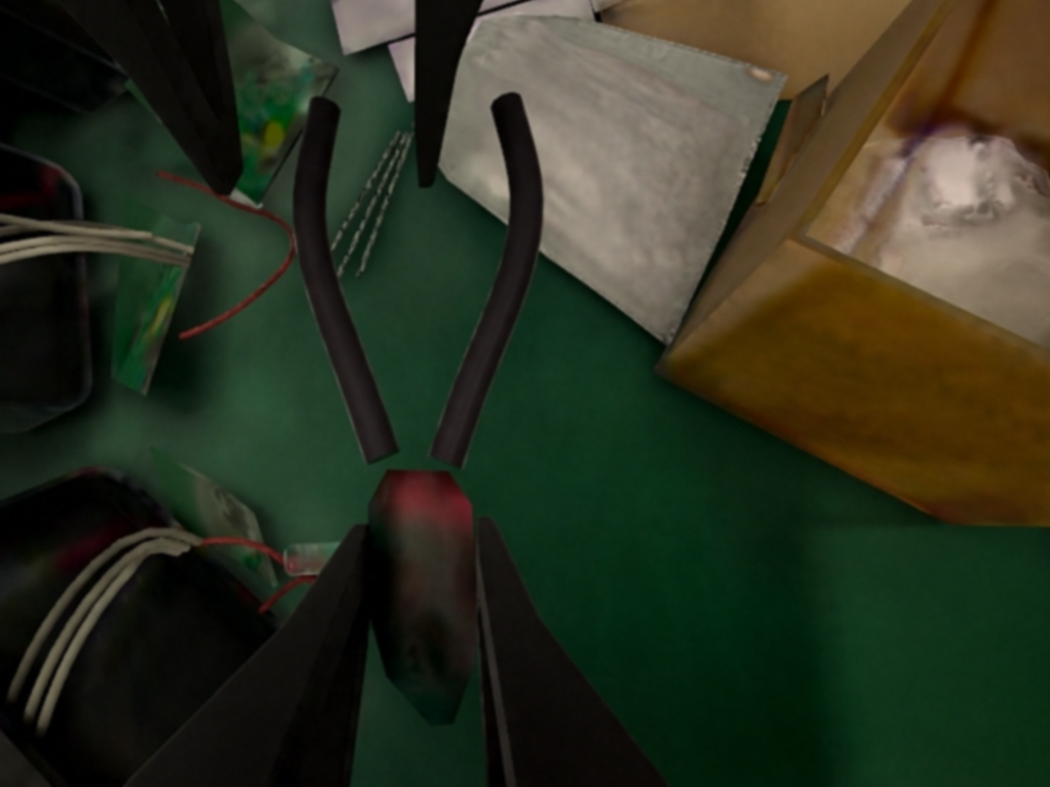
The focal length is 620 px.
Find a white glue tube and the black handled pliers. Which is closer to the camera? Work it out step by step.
White glue tube: at (357, 12), depth ≈ 33.3 cm
Black handled pliers: at (436, 656), depth ≈ 12.0 cm
Comparison: 12.0 < 33.3
Answer: black handled pliers
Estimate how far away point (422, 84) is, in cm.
11.5
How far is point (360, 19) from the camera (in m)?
0.332
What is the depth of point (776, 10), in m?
0.342
